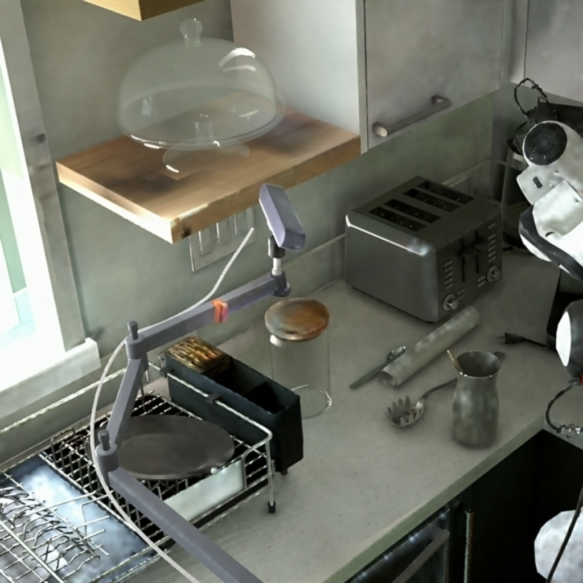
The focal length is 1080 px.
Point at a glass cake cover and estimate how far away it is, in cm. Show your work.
Location: (214, 78)
Edge pixels: (119, 79), (273, 79)
Size in the image = 273 - 119 = 154 px
Actual size ~ 24.4 cm
Distance from the camera = focal length * actual size / size in the image = 1080 * 24.4 / 154 = 171.1 cm
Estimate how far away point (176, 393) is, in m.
1.98
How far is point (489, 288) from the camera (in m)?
2.42
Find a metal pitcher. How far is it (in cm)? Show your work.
Location: (480, 385)
Edge pixels: (474, 446), (477, 350)
Size in the image = sqrt((477 - 474)**2 + (446 - 350)**2) = 96 px
Actual size ~ 17.5 cm
Distance from the camera = focal length * actual size / size in the image = 1080 * 17.5 / 96 = 196.9 cm
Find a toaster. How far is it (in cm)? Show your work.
Location: (393, 247)
Edge pixels: (345, 221), (502, 277)
Size in the image = sqrt((502 - 345)**2 + (277 - 221)**2) = 167 px
Actual size ~ 36.5 cm
Distance from the camera = focal length * actual size / size in the image = 1080 * 36.5 / 167 = 236.0 cm
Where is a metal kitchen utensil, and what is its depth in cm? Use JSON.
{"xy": [418, 406], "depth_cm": 205.8}
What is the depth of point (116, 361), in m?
2.11
